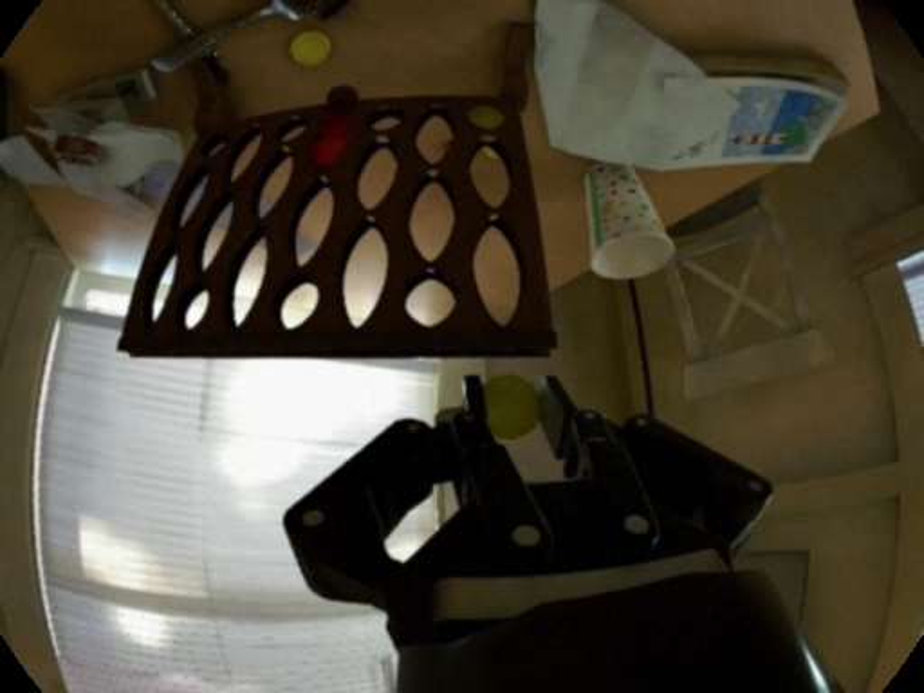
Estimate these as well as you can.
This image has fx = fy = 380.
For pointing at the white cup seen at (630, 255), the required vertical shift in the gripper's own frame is up.
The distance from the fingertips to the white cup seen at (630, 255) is 12 inches.
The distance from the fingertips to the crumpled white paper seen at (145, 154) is 16 inches.
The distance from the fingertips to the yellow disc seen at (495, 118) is 8 inches.
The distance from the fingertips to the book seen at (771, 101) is 14 inches.
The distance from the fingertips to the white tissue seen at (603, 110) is 11 inches.
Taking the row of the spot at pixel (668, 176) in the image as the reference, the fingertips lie below it.
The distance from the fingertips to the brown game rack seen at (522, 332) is 1 inch.
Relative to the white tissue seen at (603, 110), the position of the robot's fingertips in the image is lower.
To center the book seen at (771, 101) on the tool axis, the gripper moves 10 inches to the right and 9 inches up.
